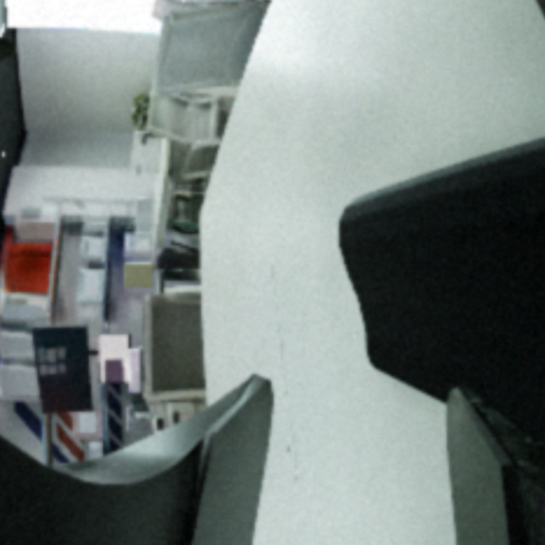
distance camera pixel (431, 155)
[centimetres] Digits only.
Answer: 33
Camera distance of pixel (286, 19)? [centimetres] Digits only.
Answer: 72
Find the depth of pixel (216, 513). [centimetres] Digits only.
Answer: 9
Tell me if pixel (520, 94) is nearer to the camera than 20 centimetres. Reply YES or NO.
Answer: NO
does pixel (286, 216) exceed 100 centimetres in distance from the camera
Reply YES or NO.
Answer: NO
